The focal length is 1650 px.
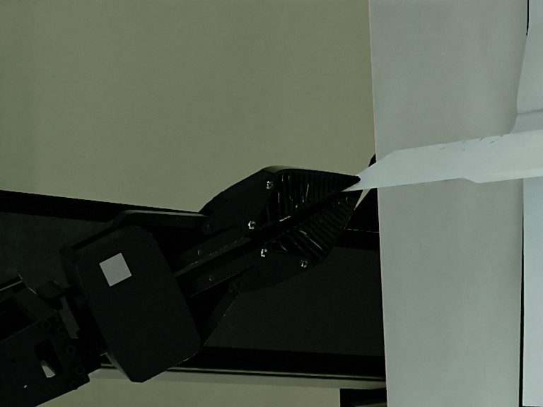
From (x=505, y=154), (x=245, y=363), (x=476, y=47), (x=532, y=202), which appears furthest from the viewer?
(x=245, y=363)

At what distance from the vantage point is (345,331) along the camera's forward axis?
1.581 metres

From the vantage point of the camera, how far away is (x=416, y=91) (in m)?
1.163

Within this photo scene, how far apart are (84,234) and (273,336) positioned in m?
0.615

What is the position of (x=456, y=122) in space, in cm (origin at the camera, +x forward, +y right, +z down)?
(112.6, 12.6, -5.5)

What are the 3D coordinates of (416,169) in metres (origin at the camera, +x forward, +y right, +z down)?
(0.925, 0.081, -0.019)

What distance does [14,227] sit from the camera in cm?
139.4

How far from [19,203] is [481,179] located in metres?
0.515

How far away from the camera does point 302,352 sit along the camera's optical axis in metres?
1.550

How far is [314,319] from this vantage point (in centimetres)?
156.2

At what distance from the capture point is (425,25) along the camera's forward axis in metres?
1.163

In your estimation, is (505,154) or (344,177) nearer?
(505,154)

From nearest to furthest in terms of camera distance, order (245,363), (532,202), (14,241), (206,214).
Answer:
1. (206,214)
2. (532,202)
3. (14,241)
4. (245,363)

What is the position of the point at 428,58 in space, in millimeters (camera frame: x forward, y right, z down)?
(1156, 110, -102)

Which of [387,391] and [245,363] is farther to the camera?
[245,363]

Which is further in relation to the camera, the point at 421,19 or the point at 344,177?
the point at 421,19

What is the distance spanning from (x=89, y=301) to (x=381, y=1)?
0.415 meters

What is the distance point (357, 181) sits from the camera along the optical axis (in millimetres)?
950

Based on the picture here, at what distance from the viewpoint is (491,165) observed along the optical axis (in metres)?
0.864

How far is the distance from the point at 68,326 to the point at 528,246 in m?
0.499

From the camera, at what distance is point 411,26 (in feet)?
3.854

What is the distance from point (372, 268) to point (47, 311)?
0.769 meters

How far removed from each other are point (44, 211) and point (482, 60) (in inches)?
18.36
